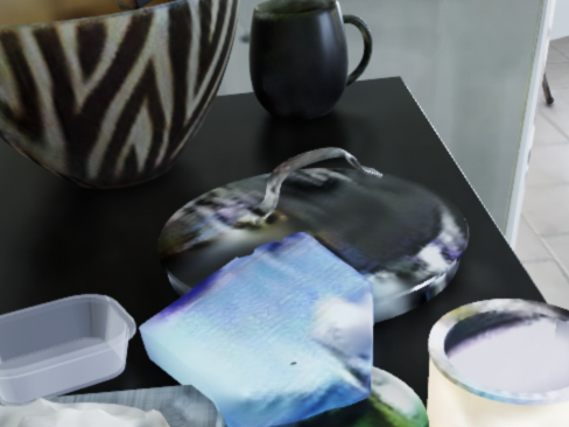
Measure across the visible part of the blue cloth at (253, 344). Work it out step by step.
Real span ≈ 12.4 cm
Edge pixels: (171, 375), (373, 300)
Span in the image = sqrt((373 - 171)^2 + (375 - 300)^2) = 215 px
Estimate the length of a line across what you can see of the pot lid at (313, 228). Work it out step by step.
Real span ≈ 21.5 cm
Edge pixels: (178, 210), (465, 250)
Span in the image = sqrt((465 - 178)^2 + (250 - 210)^2) = 290 px
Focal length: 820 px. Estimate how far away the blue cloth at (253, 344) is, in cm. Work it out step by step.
Distance = focal length * real span / span in the image = 820 * 12.4 / 215 = 47.3 cm
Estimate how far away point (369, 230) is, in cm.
55.6
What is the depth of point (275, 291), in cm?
50.2
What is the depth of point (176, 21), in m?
0.594
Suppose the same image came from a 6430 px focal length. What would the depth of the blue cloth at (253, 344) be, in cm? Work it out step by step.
Distance = focal length * real span / span in the image = 6430 * 12.4 / 215 = 370.8 cm
